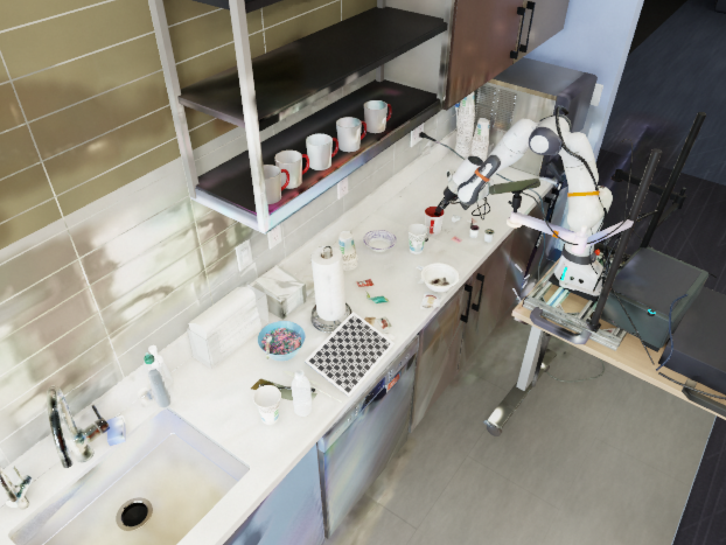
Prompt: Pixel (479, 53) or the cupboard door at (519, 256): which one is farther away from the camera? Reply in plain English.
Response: The farther one is the cupboard door at (519, 256).

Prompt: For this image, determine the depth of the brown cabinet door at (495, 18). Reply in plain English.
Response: 8.1 feet.

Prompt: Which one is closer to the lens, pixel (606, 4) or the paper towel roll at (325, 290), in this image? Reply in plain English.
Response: The paper towel roll at (325, 290) is nearer the lens.

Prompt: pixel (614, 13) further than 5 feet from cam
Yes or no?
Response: yes

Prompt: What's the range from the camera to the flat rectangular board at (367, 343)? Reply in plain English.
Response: About 7.3 feet.

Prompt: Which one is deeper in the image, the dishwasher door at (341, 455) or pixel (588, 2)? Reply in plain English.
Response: Pixel (588, 2), by depth.

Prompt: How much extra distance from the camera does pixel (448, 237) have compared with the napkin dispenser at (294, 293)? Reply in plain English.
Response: Looks like 1.4 feet.

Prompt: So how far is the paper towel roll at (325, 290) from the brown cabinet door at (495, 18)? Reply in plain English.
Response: About 4.3 feet apart.

